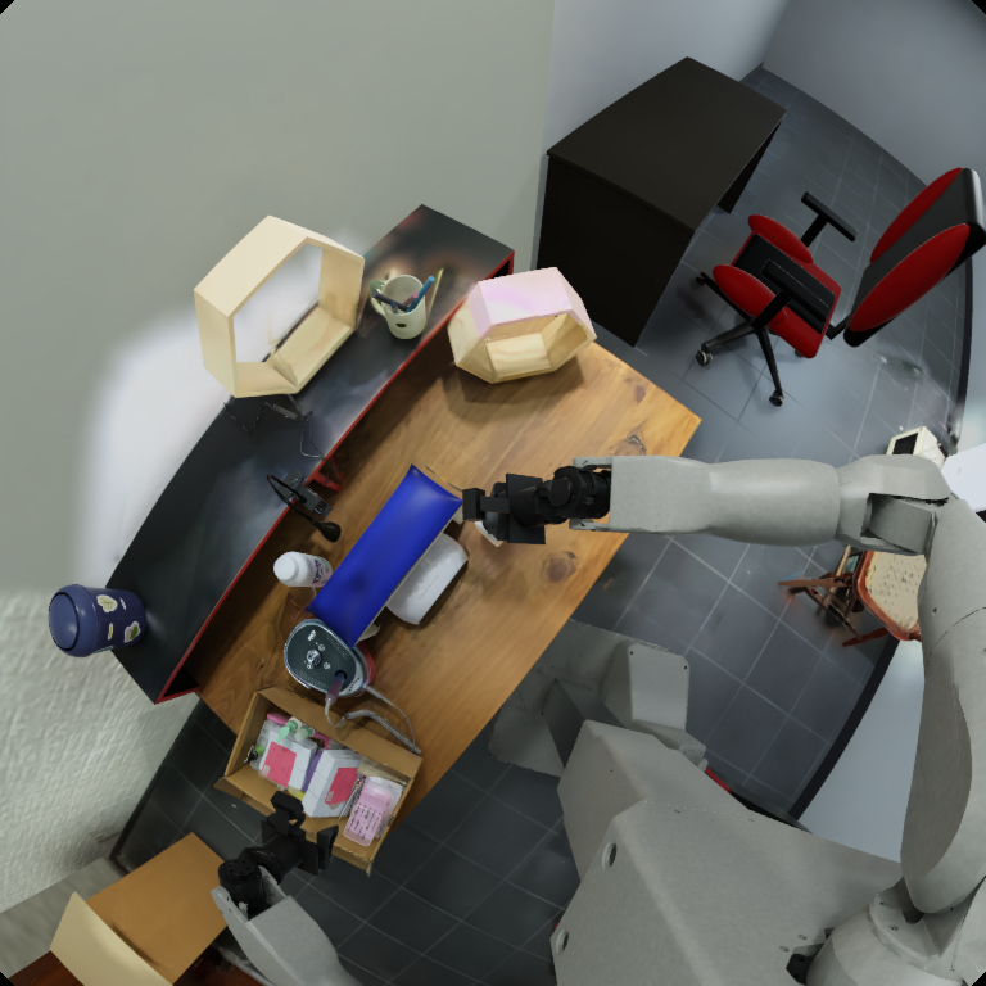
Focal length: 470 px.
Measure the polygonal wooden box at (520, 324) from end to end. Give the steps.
Physical size ≈ 26.0 cm
Opposite edges: (449, 339), (586, 312)
Size in pixels = √((586 − 449)² + (339 − 312)²) = 140 px
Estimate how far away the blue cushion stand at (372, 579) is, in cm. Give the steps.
Physical size ≈ 30.5 cm
Opposite edges: (334, 632), (441, 486)
Size in pixels = √((441 − 334)² + (632 − 486)²) = 181 px
Distance = focal length × physical size / size in pixels = 470 × 30.5 / 181 = 79.2 cm
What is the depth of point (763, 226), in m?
1.457
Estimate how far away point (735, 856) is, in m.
0.302
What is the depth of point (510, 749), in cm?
132.1
